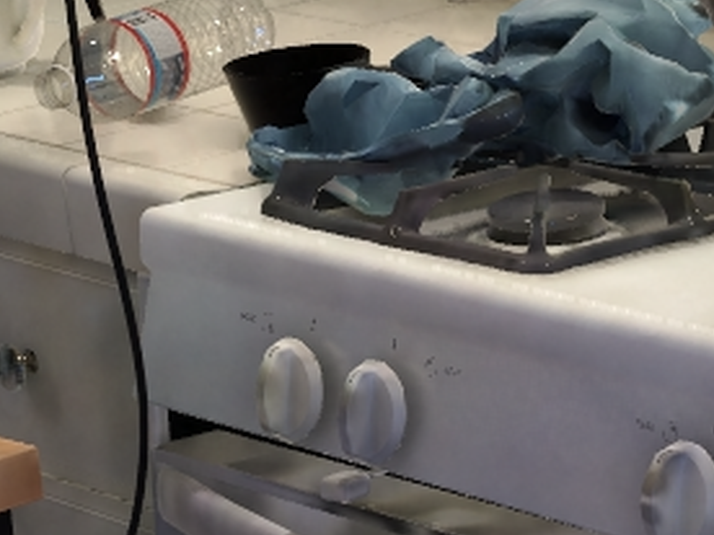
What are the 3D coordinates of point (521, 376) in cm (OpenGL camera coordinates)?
(8.6, -5.7, -246.6)

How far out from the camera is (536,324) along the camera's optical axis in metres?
2.453

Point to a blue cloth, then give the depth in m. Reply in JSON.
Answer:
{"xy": [580, 65], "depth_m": 2.680}

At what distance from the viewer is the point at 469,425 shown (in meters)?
2.496

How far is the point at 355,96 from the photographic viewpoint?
2.771m

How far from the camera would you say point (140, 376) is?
2.075 metres

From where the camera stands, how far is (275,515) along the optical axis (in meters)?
2.655

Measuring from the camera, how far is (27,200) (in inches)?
113.80

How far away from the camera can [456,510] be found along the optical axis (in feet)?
8.418

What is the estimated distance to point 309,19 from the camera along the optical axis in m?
3.247
